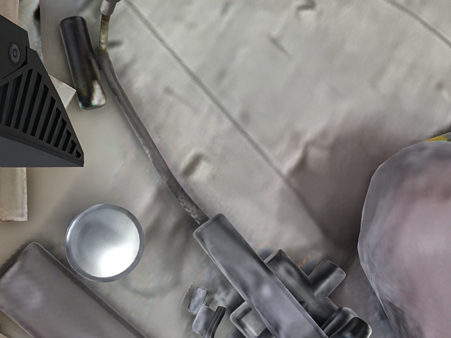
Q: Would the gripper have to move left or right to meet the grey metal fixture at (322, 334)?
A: Right.
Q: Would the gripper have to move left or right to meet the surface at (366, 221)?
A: Right.
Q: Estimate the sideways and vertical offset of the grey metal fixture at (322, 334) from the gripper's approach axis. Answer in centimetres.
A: 8.7 centimetres to the right; 3.4 centimetres down.
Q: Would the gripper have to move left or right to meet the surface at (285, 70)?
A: Right.
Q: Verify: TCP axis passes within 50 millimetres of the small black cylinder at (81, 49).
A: No.
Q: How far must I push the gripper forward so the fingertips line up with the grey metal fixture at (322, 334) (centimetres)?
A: 9.0 centimetres.
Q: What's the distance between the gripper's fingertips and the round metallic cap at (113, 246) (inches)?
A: 2.0 inches.
